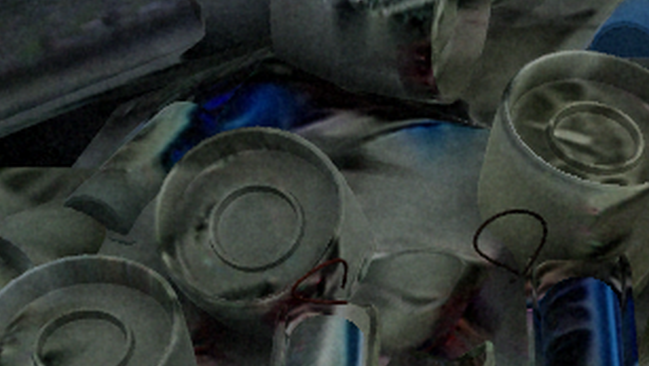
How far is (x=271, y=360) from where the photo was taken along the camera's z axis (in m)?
1.424

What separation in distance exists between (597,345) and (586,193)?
4.8 centimetres

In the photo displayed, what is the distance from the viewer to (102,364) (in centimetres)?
140.8

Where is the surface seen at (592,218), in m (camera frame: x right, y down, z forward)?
(0.073, 0.010, 1.463)

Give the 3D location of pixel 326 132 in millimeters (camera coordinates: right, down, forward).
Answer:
(1, -14, 1513)

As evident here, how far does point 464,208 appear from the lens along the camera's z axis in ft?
4.895

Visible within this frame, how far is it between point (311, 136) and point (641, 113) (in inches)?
3.68

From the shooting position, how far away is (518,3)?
1.564 meters

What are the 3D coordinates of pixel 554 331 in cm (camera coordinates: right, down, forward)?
(6.2, 4.0, 144.2)

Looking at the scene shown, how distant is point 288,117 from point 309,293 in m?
0.089

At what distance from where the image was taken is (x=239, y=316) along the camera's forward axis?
1440mm

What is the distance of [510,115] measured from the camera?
148.3 cm

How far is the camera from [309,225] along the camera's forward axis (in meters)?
1.448

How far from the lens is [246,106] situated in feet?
4.949

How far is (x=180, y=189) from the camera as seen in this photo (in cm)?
146.0

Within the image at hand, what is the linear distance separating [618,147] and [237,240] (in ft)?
0.367
